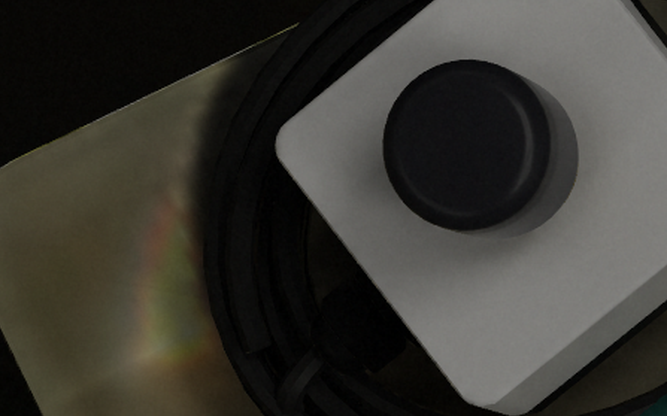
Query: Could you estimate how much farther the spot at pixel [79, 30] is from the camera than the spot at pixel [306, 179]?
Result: 895 millimetres
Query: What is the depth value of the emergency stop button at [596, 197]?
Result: 1032 millimetres
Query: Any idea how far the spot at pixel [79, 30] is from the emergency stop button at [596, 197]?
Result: 926 millimetres
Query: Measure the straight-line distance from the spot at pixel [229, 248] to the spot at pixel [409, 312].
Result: 56 millimetres
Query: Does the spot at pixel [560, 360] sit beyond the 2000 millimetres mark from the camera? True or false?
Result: false
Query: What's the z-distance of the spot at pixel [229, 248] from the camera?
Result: 1078 millimetres
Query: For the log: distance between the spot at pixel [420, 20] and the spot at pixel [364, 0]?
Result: 53 millimetres
